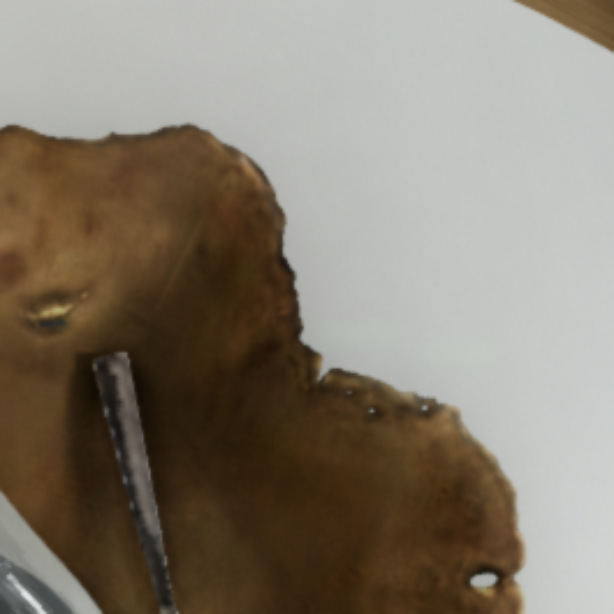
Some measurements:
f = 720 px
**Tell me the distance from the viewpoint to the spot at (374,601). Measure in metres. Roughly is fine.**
The camera is 0.25 metres from the spot at (374,601).

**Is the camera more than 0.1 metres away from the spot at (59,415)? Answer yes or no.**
Yes.

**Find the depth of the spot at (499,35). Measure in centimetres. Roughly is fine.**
Somewhere near 34 centimetres.

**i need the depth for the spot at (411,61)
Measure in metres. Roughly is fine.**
It's 0.32 metres away.

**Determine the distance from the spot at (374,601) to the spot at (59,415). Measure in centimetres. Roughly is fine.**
Approximately 13 centimetres.

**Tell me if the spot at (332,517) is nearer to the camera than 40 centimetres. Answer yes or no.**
Yes.

